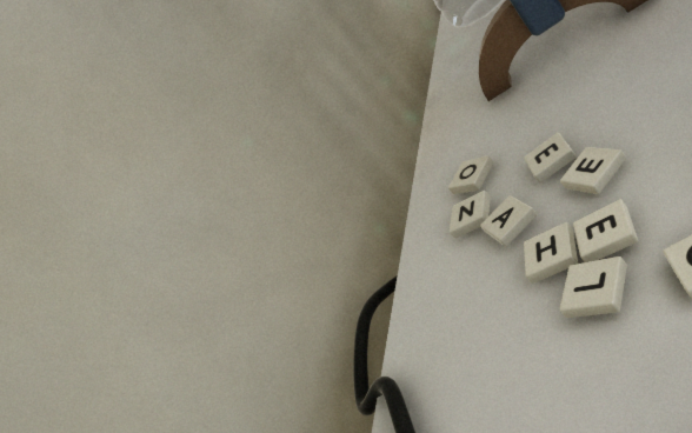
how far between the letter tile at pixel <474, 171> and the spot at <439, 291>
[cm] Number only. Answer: 6.9
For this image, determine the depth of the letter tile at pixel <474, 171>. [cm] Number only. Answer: 27.2
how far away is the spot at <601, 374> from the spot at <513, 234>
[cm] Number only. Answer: 8.1
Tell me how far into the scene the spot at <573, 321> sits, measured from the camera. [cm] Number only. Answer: 17.2
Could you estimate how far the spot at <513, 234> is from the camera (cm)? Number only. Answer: 22.2
